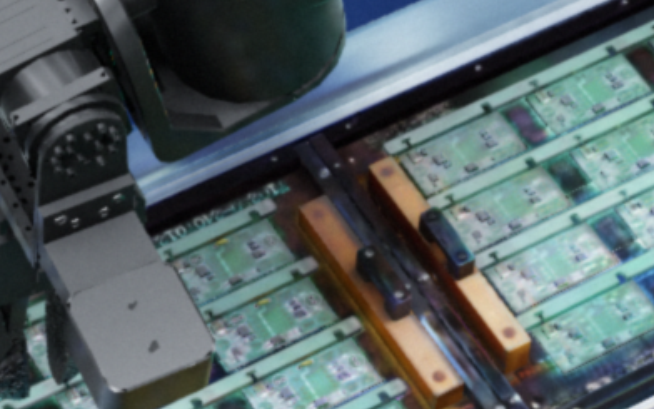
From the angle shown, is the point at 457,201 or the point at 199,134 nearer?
the point at 199,134

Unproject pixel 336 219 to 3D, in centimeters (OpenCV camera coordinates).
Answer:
(0.5, 0.8, 133.9)

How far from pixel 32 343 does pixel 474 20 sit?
0.33 metres

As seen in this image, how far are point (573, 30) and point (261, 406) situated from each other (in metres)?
0.31

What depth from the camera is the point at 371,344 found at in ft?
4.29

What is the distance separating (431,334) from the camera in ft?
4.27

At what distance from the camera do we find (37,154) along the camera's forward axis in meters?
0.93

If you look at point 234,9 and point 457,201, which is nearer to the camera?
point 234,9

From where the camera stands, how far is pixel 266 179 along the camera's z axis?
1.37 m

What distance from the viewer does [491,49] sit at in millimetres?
1425

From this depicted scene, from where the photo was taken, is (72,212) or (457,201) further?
(457,201)

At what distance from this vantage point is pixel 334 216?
1340mm

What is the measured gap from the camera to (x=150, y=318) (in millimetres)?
944

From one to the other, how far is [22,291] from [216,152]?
0.34 meters

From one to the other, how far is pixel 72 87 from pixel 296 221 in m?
0.45

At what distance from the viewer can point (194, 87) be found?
100.1 cm

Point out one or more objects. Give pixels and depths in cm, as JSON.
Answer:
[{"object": "black carrier", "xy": [286, 176], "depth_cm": 137.5}]

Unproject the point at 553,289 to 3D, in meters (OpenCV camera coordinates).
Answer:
(0.122, 0.046, 1.333)
